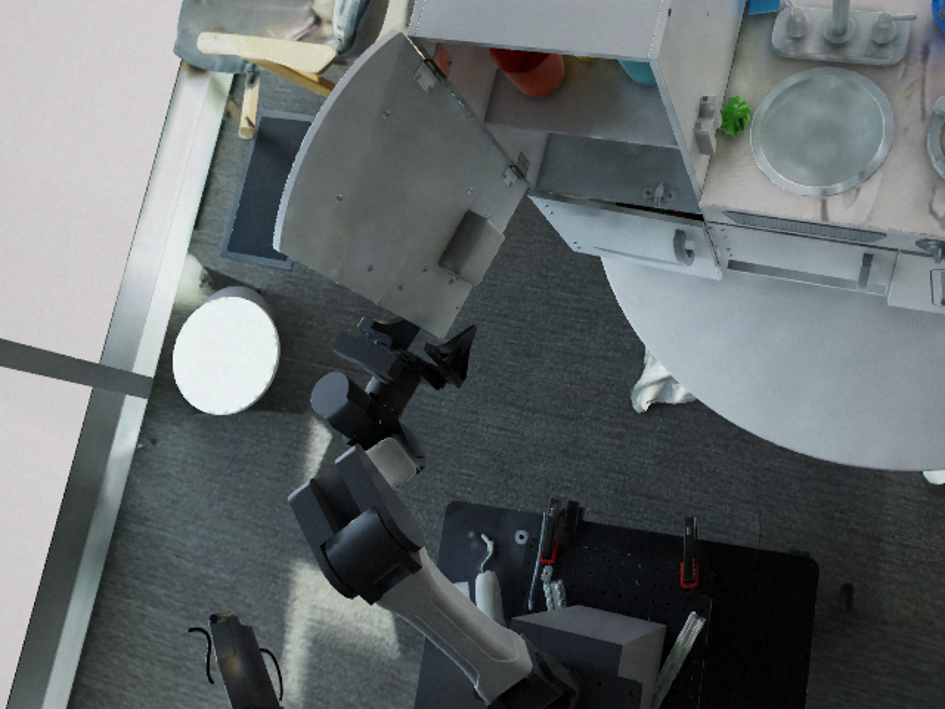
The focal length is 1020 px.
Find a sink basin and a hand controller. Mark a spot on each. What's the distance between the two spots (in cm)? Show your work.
Sink basin: pixel (839, 132), depth: about 129.6 cm
Hand controller: pixel (492, 591), depth: about 165.1 cm
Gap in the image plane: about 79.1 cm
Depth gap = 165.1 - 129.6 = 35.5 cm
Distance = sqrt(gap in the image plane^2 + depth gap^2) = sqrt(79.1^2 + 35.5^2) = 86.7 cm
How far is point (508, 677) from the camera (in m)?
1.08
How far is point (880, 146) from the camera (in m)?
1.22
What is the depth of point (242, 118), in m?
2.37
